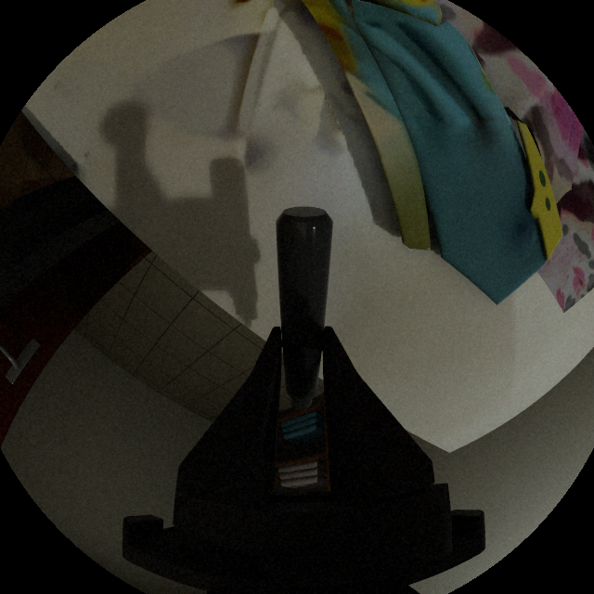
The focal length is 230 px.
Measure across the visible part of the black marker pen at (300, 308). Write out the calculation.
Physical span ≈ 1.8 cm
Opposite edges: (280, 308), (326, 308)
Span in the image = 326 - 280 = 46 px
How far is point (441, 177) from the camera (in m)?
0.105
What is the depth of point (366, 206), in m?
0.139
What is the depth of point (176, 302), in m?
1.425
